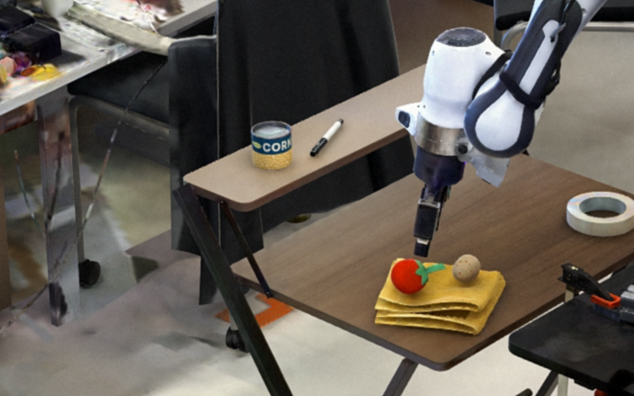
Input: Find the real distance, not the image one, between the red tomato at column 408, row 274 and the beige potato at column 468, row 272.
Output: around 0.10 m
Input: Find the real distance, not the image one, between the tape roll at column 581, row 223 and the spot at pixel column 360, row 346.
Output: around 1.20 m
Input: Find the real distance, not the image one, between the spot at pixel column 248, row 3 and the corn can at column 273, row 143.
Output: around 0.93 m
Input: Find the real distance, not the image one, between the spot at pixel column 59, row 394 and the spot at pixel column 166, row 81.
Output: around 0.68 m
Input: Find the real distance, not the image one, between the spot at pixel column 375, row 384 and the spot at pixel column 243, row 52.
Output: around 0.72 m
